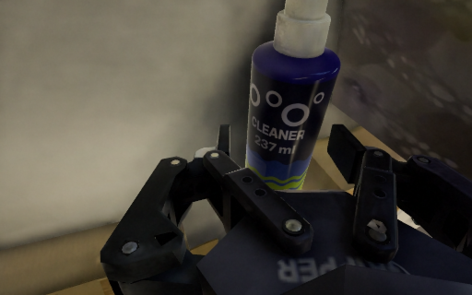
**Must the end effector translate rightward to align with the spot at (x=197, y=100)?**
No.

**Relative to my gripper, is the spot at (x=244, y=88) on the left or the right?**
Left.

**Is moving up or moving down in the wrist cam view what aims the gripper at the spot at (x=197, y=100)?**
Up.

**Estimate how much forward motion is left before the fingertips draw level with the spot at (x=244, y=88).**
18mm.

**How far to the side of the end effector does the spot at (x=234, y=134) lie?**
30mm to the left.

**What's the approach distance from the fingertips to the spot at (x=234, y=134)?**
26mm.

